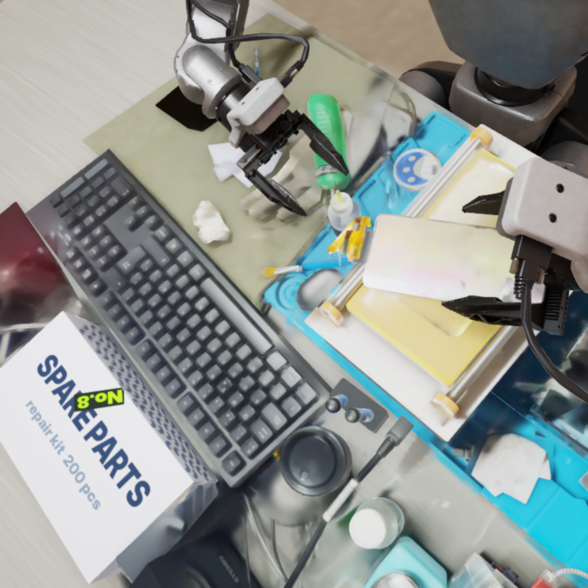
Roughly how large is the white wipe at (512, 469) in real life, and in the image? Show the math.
True size ≈ 5.5 cm
Endpoints: (503, 492), (526, 439)
Size in the image = √((526 - 503)² + (492 - 439)²) = 58 px
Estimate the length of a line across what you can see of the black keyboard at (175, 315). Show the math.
True size ≈ 14.1 cm
Endpoints: (129, 352), (227, 275)
Size in the image = √((227 - 129)² + (352 - 275)²) = 125 px
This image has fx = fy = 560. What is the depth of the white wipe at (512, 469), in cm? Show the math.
Depth = focal length · true size / size in the image = 560 · 5.5 / 58 = 53.1 cm
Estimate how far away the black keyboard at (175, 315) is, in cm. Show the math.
Depth = focal length · true size / size in the image = 560 · 14.1 / 125 = 63.2 cm
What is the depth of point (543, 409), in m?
0.53
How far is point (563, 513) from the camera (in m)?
0.51
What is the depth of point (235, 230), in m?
0.69
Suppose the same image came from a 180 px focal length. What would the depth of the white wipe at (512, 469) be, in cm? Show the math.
Depth = focal length · true size / size in the image = 180 · 5.5 / 58 = 17.1 cm
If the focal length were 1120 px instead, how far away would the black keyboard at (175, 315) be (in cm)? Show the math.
Depth = focal length · true size / size in the image = 1120 · 14.1 / 125 = 126.3 cm
